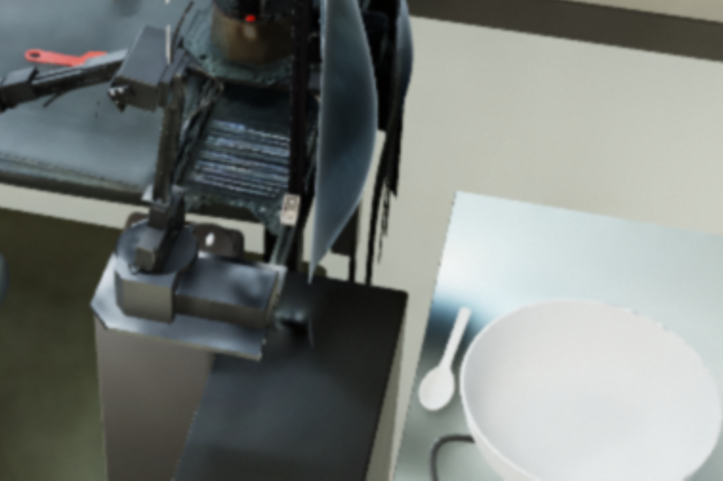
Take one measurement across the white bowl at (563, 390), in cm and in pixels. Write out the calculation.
Real size ~ 24.7 cm
Edge pixels: (459, 390), (717, 390)
Size in pixels = 717 - 459 = 258 px
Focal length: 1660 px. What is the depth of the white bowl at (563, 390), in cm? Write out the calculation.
Depth = focal length * real size / size in pixels = 1660 * 24.7 / 258 = 158.9 cm
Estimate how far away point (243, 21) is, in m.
2.355
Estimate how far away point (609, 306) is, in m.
1.682
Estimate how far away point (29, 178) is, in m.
2.262
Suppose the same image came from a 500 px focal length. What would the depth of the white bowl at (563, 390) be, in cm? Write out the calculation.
Depth = focal length * real size / size in pixels = 500 * 24.7 / 258 = 47.9 cm
